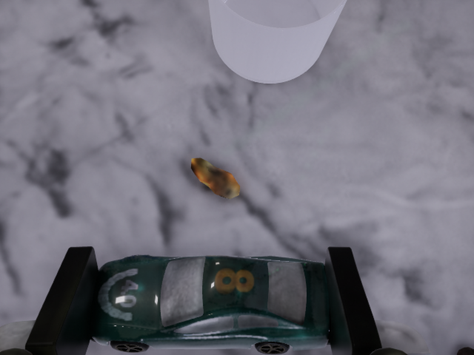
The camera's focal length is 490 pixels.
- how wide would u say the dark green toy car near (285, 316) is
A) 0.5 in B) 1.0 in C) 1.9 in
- B) 1.0 in
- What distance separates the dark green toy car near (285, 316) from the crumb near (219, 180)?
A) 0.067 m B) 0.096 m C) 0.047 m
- A) 0.067 m
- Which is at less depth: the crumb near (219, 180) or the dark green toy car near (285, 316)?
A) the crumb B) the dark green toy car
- B) the dark green toy car
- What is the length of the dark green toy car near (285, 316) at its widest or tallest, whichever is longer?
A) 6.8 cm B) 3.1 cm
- A) 6.8 cm
